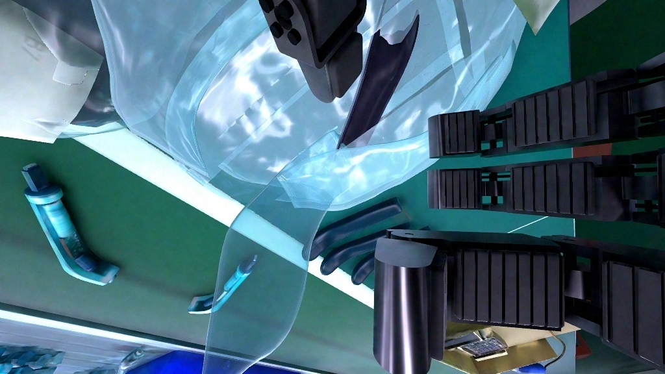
How far does the camera sit from the dark blue cover at pixel (351, 249)? A rough figure will do.
Answer:
about 0.27 metres
The spot at pixel (39, 237) farther than the spot at pixel (538, 142) by? A rough figure will do.
Answer:
about 0.15 metres
What's the camera's distance to the spot at pixel (361, 300)? A rough figure will do.
Answer:
about 0.38 metres
